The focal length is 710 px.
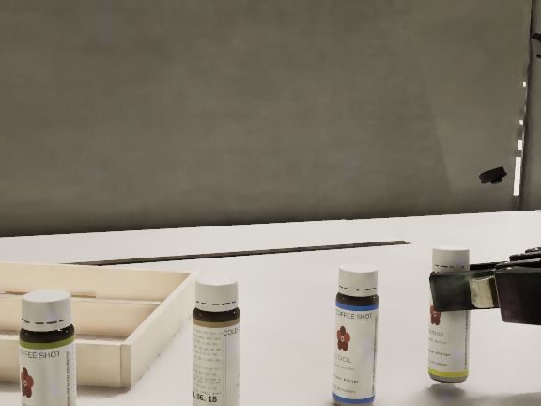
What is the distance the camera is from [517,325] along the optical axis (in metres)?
0.541

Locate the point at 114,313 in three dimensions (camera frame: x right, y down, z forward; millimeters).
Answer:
(-109, 77, 502)

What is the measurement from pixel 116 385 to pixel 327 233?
514 mm

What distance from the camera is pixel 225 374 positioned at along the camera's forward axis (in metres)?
0.355

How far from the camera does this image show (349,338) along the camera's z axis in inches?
15.09

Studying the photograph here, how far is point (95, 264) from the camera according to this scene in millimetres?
731

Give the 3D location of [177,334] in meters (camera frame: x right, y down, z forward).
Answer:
(-0.067, 0.094, 0.514)

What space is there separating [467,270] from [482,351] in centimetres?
10.4

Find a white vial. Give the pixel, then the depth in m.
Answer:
(41, 374), 0.321 m

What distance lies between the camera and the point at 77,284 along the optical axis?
0.598 metres

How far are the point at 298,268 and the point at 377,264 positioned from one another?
0.282 ft

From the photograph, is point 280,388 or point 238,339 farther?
point 280,388

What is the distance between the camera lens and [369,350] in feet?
1.263

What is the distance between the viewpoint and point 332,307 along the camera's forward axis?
1.911 feet

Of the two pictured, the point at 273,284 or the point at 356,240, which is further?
the point at 356,240

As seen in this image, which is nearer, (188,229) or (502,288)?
(502,288)

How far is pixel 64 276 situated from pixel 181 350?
16.6 cm

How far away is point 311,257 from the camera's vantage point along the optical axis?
76.9 cm
